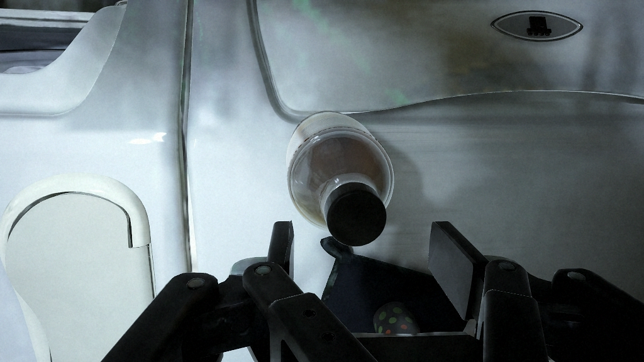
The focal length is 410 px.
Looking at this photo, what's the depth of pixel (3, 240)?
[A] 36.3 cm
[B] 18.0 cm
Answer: [A] 36.3 cm
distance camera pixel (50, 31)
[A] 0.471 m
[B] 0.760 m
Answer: [B] 0.760 m
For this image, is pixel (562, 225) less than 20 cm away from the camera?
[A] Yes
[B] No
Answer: [B] No
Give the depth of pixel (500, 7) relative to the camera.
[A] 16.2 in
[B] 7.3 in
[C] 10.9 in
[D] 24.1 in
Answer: [A] 16.2 in
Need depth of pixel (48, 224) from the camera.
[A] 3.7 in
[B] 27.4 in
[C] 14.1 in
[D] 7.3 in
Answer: [C] 14.1 in
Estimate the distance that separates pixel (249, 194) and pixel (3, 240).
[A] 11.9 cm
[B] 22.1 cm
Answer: [B] 22.1 cm
